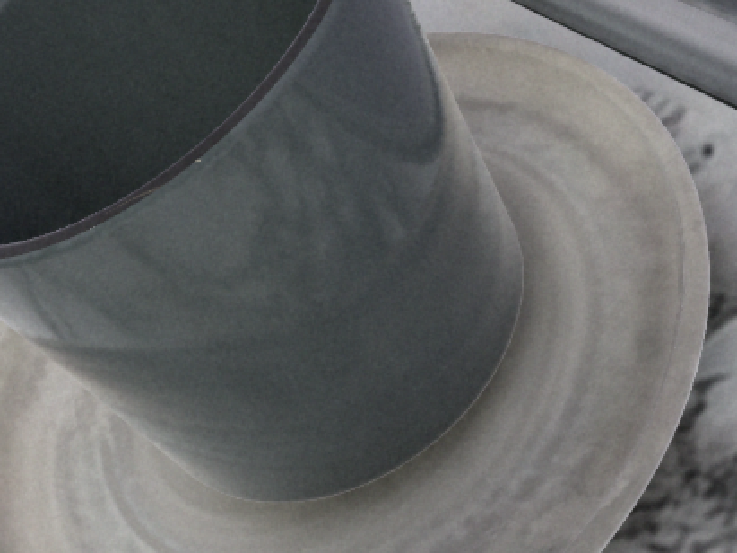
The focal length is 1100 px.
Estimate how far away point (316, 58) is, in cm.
15.7
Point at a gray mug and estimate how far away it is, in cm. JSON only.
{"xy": [307, 133], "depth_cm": 16.1}
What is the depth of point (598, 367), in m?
0.208
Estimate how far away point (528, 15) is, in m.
0.288
